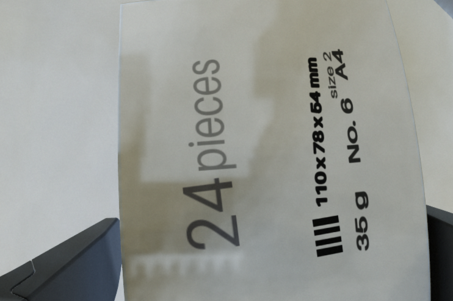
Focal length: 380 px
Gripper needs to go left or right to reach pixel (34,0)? left
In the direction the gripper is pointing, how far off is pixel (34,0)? 21.4 centimeters
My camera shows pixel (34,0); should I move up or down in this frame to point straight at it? up
